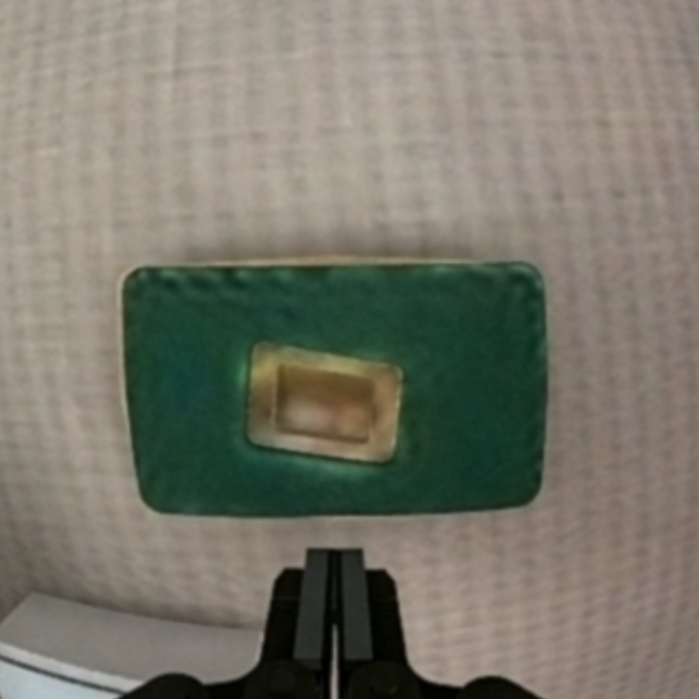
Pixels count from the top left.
Could you figure out which of the spot at (222,640) and the spot at (171,366) is farther away?
Answer: The spot at (222,640).
Is the separation between the spot at (304,440) and the camera under 0.062 metres? Write 1 for yes and 0 for no.
Answer: 0
What depth would a depth sensor at the camera report for the spot at (428,336)?
Answer: 0.121 metres.
Tell me the distance between the spot at (222,640) and the spot at (428,336).
Answer: 0.126 metres.
